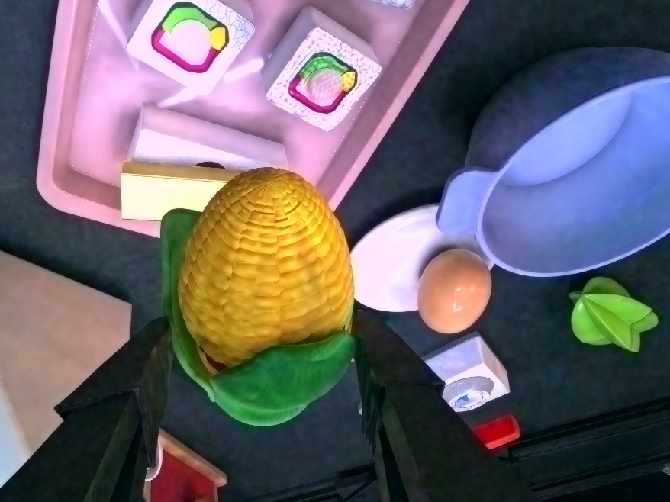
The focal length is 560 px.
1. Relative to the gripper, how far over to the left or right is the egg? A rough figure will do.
4in to the right
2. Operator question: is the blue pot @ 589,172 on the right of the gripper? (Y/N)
Y
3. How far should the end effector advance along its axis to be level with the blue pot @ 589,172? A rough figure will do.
around 7in
